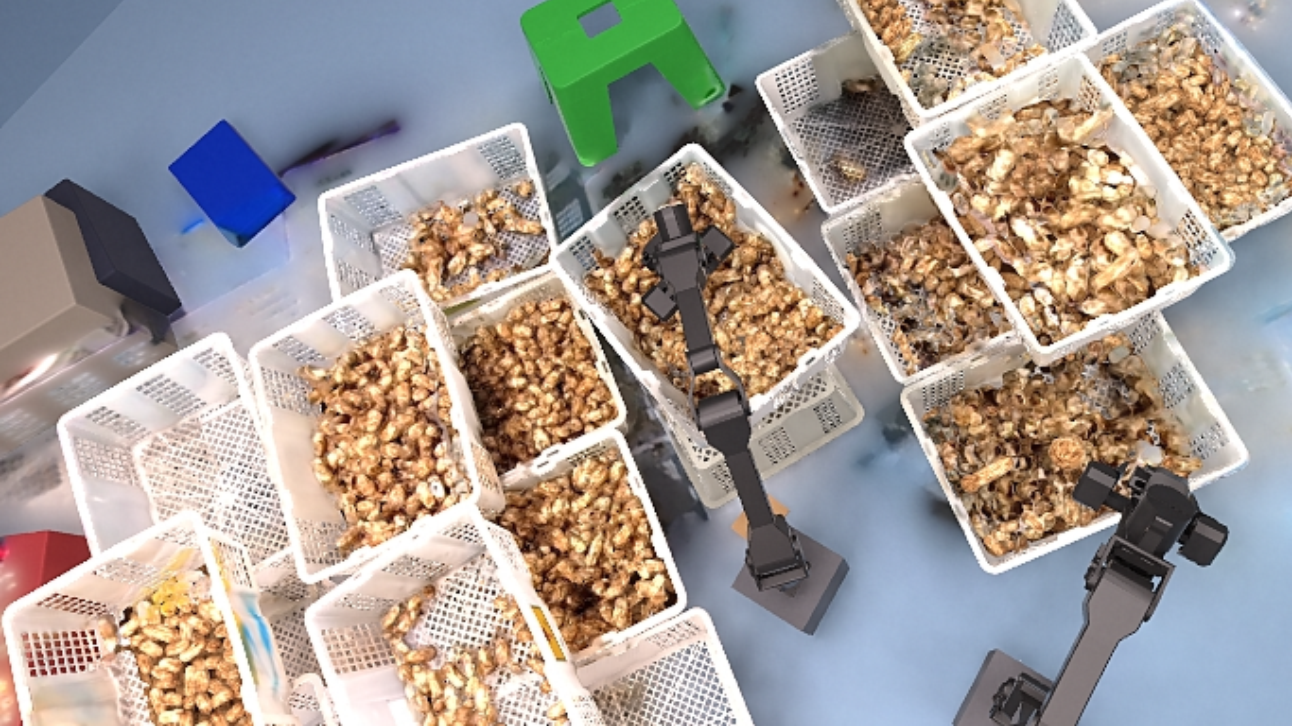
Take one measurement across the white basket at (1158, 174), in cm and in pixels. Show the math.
Real span ≈ 36.2 cm
Opposite edges: (972, 261), (1157, 147)
Apparent span = sqrt((1157 - 972)^2 + (261 - 147)^2) = 217 px
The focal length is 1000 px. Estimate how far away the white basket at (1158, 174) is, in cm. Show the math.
Distance = focal length * real span / apparent span = 1000 * 36.2 / 217 = 166.8 cm
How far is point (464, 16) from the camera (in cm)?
245.2
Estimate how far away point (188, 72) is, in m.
2.548
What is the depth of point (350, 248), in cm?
216.4
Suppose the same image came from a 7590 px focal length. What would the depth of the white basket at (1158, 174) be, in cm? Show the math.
Distance = focal length * real span / apparent span = 7590 * 36.2 / 217 = 1266.2 cm
